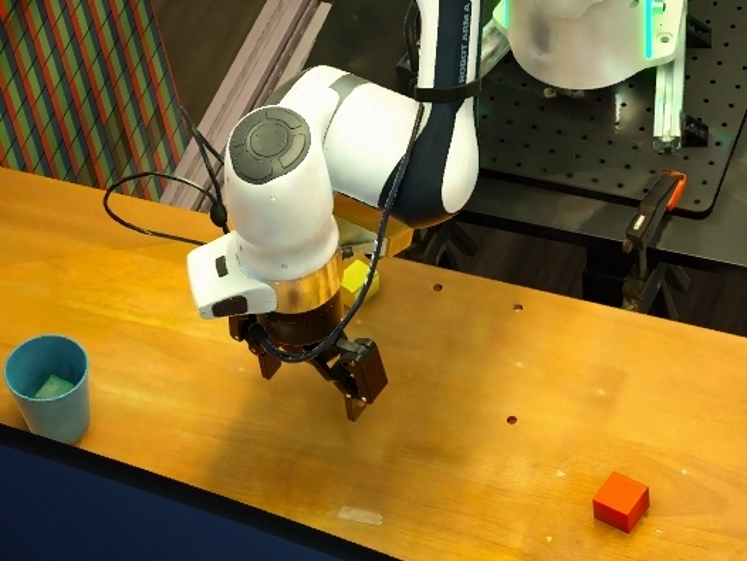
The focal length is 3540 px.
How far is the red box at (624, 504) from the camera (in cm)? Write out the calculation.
True size ≈ 4.9 cm
Opposite edges: (597, 490), (644, 514)
Apparent size = √((644 − 597)² + (514 − 490)²) = 53 px
Distance from the camera = focal length × true size ÷ apparent size = 3540 × 4.9 ÷ 53 = 327.3 cm
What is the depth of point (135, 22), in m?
4.105
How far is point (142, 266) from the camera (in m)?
3.383
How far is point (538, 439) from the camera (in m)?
3.218
